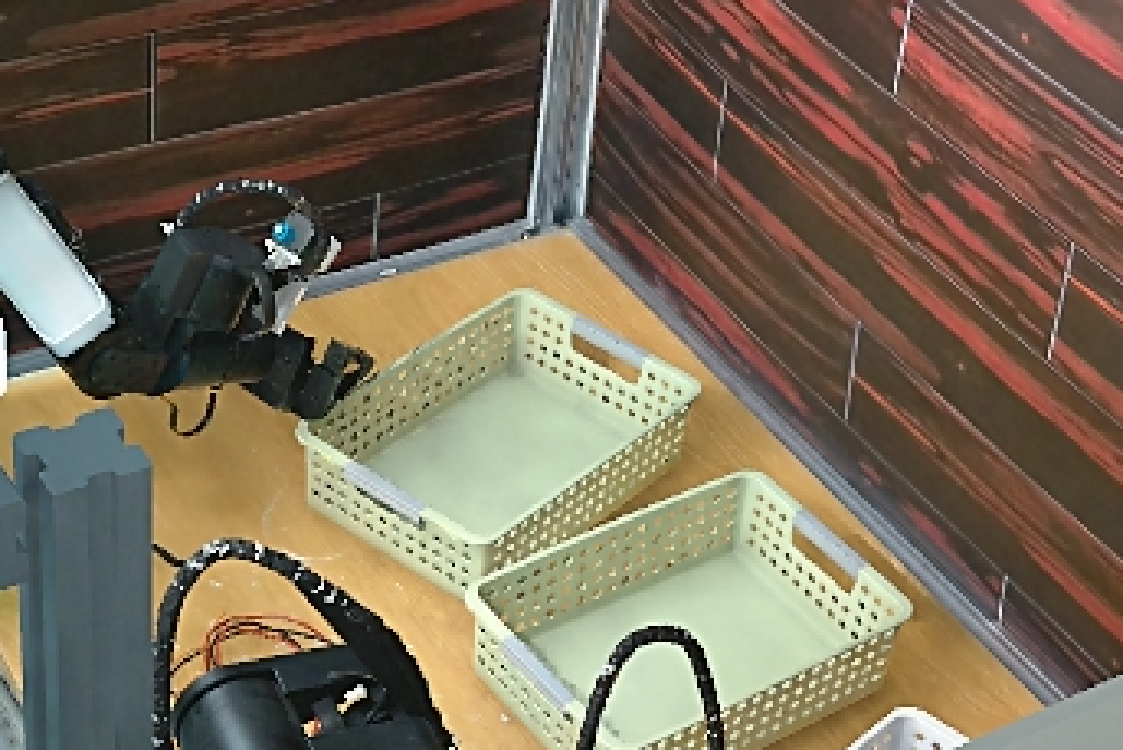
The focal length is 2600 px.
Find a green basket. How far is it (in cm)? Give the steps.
Position in the image: (456, 489)
Endpoints: (350, 532), (646, 350)
Size in the image = √((646 - 350)² + (532 - 350)²) = 347 px
Real size ≈ 30.3 cm
Depth = focal length · real size / size in the image = 2600 · 30.3 / 347 = 227.0 cm
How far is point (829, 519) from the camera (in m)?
2.224
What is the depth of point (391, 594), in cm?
207.1
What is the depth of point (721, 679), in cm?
203.8
